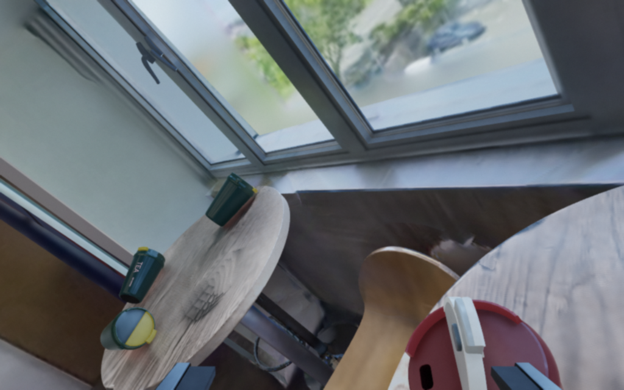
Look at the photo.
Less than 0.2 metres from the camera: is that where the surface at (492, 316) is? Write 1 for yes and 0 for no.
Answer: 0
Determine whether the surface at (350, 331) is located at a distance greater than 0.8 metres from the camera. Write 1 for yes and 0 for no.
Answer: 1
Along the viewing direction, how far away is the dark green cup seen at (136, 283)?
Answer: 0.99 metres
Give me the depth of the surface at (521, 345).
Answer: 0.21 metres
